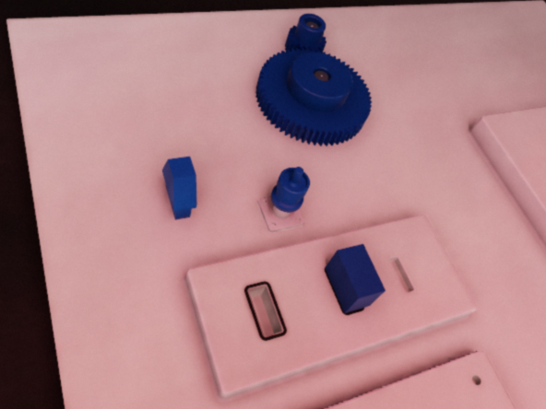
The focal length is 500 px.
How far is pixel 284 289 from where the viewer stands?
0.202 metres

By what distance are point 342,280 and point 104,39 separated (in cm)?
17.8

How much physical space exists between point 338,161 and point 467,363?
11.1cm

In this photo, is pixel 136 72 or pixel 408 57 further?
pixel 408 57

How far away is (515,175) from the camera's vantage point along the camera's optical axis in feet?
0.871

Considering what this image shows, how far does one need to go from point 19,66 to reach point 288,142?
134 mm

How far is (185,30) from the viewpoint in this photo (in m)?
0.283

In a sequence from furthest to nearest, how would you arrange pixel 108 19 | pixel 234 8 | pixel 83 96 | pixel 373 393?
pixel 234 8 → pixel 108 19 → pixel 83 96 → pixel 373 393

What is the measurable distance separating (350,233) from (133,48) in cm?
15.1

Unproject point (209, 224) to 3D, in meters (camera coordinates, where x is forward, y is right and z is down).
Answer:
(0.221, -0.028, 0.009)

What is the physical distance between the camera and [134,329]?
0.623 ft

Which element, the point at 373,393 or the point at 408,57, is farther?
the point at 408,57

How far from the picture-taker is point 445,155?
10.88 inches

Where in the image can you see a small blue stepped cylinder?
(290, 196)

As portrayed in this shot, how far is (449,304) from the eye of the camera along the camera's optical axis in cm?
21.6

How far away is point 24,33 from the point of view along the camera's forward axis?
0.256 meters

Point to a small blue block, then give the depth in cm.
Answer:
(183,200), 20.6 cm

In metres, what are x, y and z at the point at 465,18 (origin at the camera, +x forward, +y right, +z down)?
(0.355, 0.137, -0.133)

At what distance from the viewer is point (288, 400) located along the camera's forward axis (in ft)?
0.618
